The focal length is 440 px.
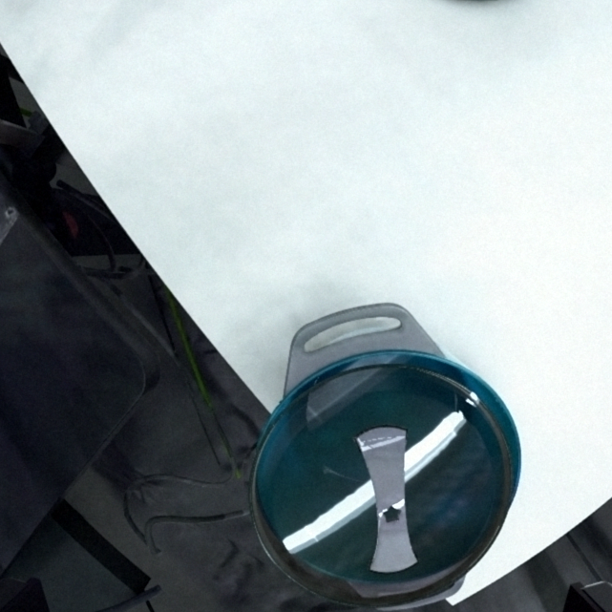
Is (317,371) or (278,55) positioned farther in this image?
(278,55)

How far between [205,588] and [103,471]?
1.624 ft

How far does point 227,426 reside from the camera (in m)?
1.08

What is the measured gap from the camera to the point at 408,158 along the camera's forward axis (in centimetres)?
22.8

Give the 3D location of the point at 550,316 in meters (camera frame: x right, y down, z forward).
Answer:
(0.143, 0.006, 0.229)

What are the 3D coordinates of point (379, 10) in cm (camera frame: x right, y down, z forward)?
(4.3, -17.6, 21.8)

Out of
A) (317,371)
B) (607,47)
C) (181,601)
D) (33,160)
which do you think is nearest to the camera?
(317,371)

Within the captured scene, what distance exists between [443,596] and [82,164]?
320 millimetres

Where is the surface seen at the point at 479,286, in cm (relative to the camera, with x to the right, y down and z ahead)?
(9.7, -1.1, 23.2)

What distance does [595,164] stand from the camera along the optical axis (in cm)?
21.4

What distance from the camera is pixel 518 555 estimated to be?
248 millimetres

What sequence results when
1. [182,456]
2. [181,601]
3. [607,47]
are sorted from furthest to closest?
[181,601], [182,456], [607,47]

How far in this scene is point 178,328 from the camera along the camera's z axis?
1061mm

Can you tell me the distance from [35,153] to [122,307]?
2.828 ft

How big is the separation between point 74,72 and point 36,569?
0.39 metres

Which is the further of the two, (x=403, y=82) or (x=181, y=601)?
(x=181, y=601)

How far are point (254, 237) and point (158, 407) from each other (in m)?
0.98

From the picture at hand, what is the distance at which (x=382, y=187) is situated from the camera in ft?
0.76

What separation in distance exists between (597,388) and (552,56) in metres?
0.21

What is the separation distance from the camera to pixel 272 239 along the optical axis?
24.1 centimetres

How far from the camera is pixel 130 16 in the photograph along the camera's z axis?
23.3 cm

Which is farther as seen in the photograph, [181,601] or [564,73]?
[181,601]

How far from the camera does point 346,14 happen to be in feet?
0.72
